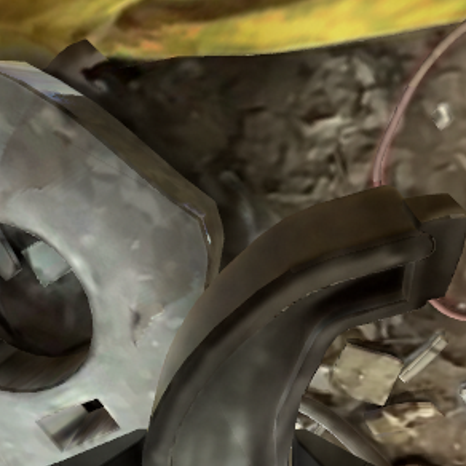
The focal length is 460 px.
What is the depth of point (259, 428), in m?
0.116
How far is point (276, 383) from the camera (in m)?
0.110
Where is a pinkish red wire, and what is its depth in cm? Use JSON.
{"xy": [452, 37], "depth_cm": 15.2}
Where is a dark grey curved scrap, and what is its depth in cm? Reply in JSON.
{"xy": [377, 232], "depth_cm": 9.1}
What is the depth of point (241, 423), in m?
0.116
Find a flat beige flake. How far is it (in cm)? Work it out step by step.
Location: (353, 374)
Endpoints: (337, 359), (392, 386)
Apparent span = sqrt((392 - 337)**2 + (386 - 359)**2) = 61 px
Physical span ~ 2.9 cm
Depth = focal length * physical span / apparent span = 460 * 2.9 / 61 = 21.9 cm
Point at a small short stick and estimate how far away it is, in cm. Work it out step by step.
Location: (436, 348)
Endpoints: (402, 379), (445, 338)
Apparent span = sqrt((445 - 402)**2 + (379 - 338)**2) = 59 px
Physical span ~ 2.8 cm
Depth = focal length * physical span / apparent span = 460 * 2.8 / 59 = 21.8 cm
